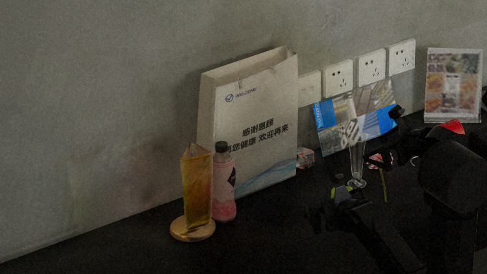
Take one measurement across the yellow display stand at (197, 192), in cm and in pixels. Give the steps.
Physical span: about 23.1 cm
Endpoints: (190, 242), (204, 148)
Span in the image = sqrt((204 - 190)^2 + (242 - 148)^2) = 95 px
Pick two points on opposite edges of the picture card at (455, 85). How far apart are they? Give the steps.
Physical span: about 14.8 cm
Endpoints: (426, 84), (481, 86)
Span in the image = sqrt((481 - 426)^2 + (86 - 84)^2) = 55 px
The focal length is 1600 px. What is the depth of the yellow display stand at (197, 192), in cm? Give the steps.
Depth = focal length * physical span / span in the image = 1600 * 23.1 / 95 = 389.1 cm
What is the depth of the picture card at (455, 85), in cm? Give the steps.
Depth = focal length * physical span / span in the image = 1600 * 14.8 / 55 = 430.5 cm
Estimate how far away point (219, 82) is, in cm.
385.0
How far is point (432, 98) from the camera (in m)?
4.269
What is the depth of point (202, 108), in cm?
384.5
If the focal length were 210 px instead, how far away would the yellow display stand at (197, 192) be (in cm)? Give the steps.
Depth = focal length * physical span / span in the image = 210 * 23.1 / 95 = 51.1 cm
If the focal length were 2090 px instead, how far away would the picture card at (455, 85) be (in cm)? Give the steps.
Depth = focal length * physical span / span in the image = 2090 * 14.8 / 55 = 562.4 cm
